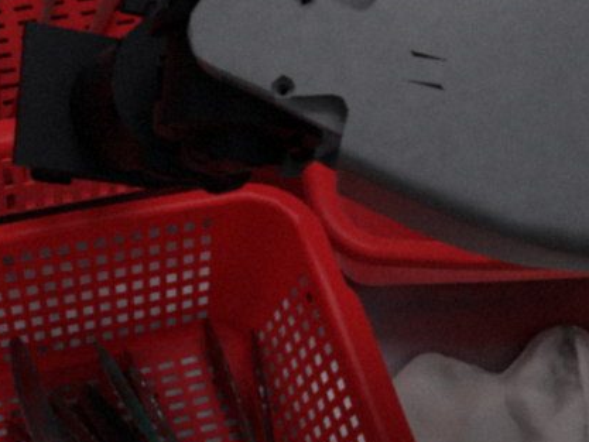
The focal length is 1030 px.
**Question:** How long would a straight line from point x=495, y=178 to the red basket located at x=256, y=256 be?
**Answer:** 34.4 centimetres

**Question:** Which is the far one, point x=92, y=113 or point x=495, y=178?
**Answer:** point x=92, y=113

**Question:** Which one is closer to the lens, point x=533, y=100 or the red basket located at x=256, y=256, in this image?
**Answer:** point x=533, y=100

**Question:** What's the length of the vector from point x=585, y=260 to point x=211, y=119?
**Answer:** 13.0 centimetres

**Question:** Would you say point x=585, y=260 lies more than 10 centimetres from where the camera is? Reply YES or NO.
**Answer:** YES

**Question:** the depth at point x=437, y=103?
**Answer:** 32.6 centimetres

